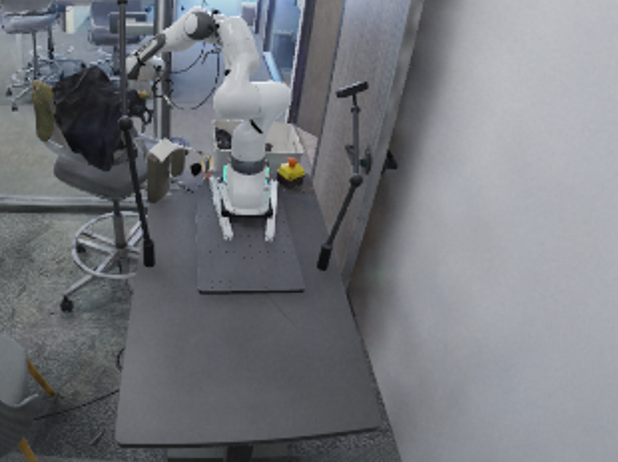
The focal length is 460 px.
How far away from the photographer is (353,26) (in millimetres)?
1993

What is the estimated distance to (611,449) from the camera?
78.3 centimetres

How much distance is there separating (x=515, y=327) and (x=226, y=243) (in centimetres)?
88.6

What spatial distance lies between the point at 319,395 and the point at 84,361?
1.344 meters

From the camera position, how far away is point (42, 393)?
5.580 feet

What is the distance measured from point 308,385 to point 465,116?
947 millimetres

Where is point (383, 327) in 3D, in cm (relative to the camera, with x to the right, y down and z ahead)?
(34.0, 43.7, 204.7)

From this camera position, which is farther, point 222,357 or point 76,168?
point 76,168

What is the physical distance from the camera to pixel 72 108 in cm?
132.7

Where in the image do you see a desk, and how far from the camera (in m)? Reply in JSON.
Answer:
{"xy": [200, 367], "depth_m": 1.060}

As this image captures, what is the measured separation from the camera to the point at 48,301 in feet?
6.864

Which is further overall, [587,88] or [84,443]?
[84,443]

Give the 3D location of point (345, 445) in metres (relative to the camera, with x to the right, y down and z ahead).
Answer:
(0.167, 0.906, 1.814)

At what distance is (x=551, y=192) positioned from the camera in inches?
40.68

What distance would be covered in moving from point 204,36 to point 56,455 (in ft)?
5.525

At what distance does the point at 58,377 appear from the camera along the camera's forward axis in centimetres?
178.4

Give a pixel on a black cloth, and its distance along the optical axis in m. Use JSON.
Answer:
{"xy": [82, 128], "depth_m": 1.345}

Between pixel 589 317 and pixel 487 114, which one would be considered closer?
pixel 589 317

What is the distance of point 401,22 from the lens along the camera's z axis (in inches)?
54.92
